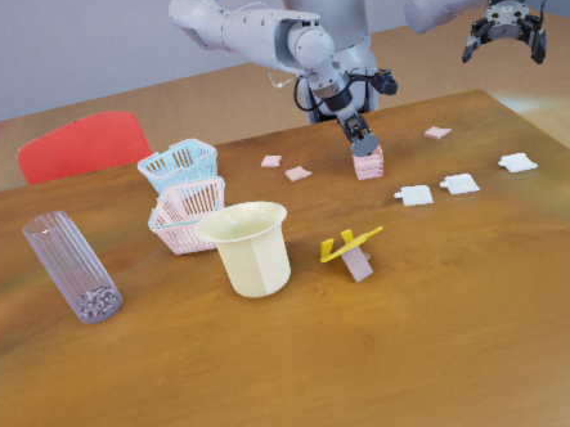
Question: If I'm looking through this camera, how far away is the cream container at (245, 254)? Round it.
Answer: About 0.70 meters.

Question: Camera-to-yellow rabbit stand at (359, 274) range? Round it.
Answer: 0.73 meters, roughly.

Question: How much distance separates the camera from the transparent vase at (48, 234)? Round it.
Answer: The depth is 0.68 meters.

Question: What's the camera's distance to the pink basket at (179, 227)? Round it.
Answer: 0.83 meters from the camera.

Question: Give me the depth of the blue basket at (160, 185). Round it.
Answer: Depth: 1.03 meters.

